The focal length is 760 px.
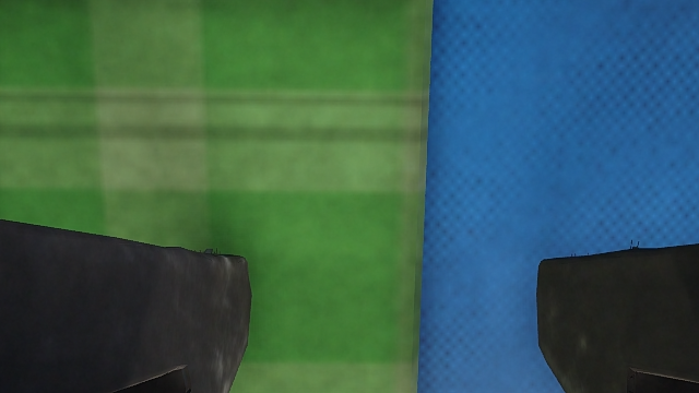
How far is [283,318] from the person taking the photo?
0.11m

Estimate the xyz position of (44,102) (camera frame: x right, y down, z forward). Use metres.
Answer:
(-0.040, -0.012, 0.100)

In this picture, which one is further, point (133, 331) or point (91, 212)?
point (91, 212)

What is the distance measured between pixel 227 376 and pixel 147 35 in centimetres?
4.4

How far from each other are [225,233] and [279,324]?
0.02 metres

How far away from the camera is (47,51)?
98 mm

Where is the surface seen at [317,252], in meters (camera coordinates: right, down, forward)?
(-0.004, 0.008, 0.106)

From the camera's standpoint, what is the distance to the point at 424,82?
100mm

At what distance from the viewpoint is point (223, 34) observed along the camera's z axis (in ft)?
0.32

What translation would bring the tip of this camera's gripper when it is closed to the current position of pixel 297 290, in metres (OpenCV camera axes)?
(-0.013, 0.001, 0.006)

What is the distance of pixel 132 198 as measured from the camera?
10.3cm

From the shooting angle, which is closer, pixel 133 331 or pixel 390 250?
pixel 133 331

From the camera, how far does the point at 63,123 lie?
10.1 cm

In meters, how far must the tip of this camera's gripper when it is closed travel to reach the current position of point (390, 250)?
0.006

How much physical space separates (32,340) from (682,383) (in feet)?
0.20

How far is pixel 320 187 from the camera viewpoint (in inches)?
4.06

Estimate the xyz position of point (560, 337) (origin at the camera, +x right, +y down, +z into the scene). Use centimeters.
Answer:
(2.6, 1.7, 9.1)

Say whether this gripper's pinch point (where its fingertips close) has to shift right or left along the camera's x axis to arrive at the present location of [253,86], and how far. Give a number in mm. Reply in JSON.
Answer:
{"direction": "left", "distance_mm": 18}

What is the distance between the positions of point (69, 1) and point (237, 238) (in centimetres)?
3.8

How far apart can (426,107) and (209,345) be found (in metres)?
0.04

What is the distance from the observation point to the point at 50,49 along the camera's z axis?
9.8cm

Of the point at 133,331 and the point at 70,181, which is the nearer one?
the point at 133,331

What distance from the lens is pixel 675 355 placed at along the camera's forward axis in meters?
0.07

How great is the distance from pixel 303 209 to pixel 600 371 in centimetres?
4.4
